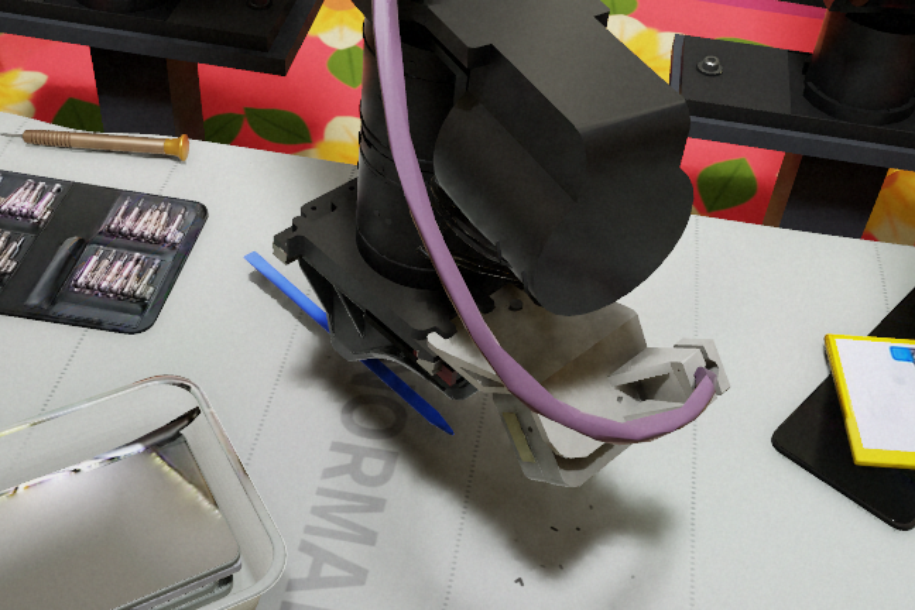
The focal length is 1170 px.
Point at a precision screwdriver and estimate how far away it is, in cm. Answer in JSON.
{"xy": [171, 144], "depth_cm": 65.2}
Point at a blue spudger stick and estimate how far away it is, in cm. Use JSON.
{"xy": [394, 386], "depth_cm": 52.6}
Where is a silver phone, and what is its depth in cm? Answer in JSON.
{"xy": [158, 602], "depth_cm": 43.8}
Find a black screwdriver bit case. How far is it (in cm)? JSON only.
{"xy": [102, 260], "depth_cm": 58.8}
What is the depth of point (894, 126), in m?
0.677
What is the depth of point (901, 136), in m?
0.674
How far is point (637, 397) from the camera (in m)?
0.415
